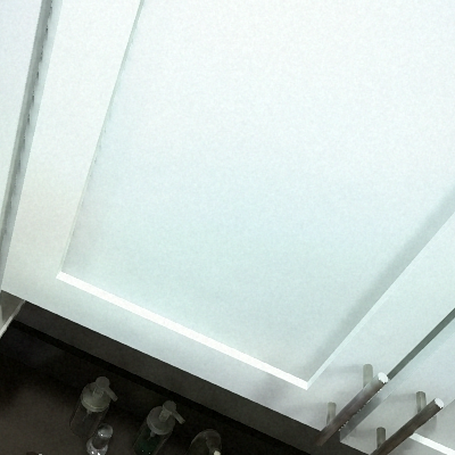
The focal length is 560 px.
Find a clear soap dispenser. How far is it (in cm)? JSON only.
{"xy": [159, 429], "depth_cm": 112.6}
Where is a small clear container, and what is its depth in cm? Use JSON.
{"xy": [98, 448], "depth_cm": 114.8}
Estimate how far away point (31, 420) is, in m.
1.167
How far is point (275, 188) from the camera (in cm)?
49.5
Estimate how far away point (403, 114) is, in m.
0.433
